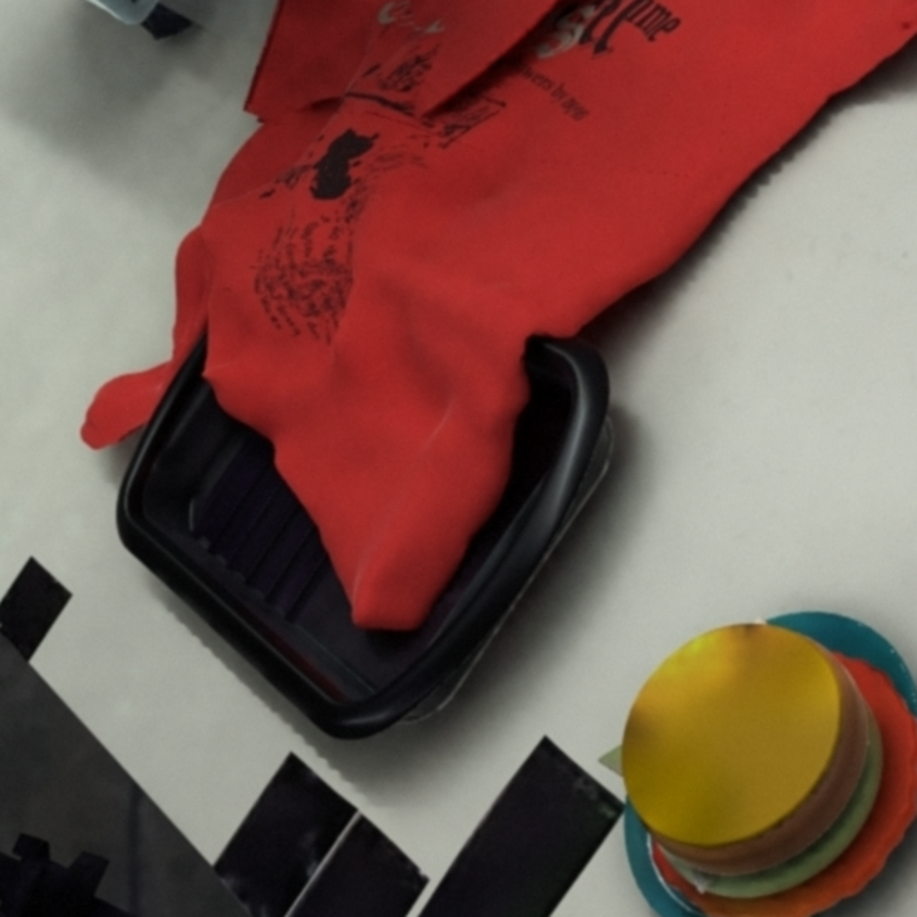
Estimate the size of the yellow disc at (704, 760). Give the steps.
Real size: about 6.4 cm
Edge pixels: (644, 821), (818, 647)
Size in pixels = sqrt((818 - 644)^2 + (821 - 647)^2) = 246 px
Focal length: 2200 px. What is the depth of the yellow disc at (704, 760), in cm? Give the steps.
Depth = focal length * real size / size in pixels = 2200 * 6.4 / 246 = 57.2 cm
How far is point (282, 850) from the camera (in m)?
0.753
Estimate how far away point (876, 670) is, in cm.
59.2
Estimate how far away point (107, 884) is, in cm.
219.6
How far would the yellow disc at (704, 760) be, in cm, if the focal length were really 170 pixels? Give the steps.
Depth = focal length * real size / size in pixels = 170 * 6.4 / 246 = 4.4 cm
